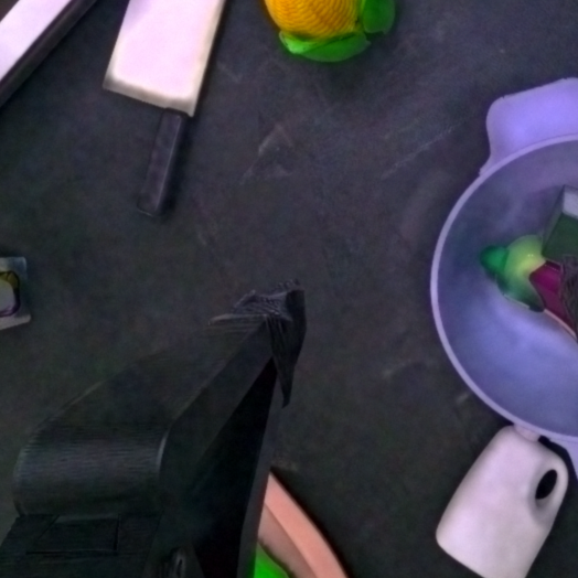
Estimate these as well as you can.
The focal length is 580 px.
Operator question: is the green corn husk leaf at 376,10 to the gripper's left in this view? yep
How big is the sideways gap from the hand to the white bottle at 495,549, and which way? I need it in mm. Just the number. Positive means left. -41
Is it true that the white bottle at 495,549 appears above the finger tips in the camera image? nope
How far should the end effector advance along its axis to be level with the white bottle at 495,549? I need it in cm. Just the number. 2.7
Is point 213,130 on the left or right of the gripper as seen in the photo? left
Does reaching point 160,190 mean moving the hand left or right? left
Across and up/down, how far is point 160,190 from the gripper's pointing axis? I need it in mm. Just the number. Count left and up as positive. [123, -48]
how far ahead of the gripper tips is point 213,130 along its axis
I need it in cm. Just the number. 16.5
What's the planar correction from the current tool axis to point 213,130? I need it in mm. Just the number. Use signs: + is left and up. [97, -23]
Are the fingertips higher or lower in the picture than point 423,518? higher
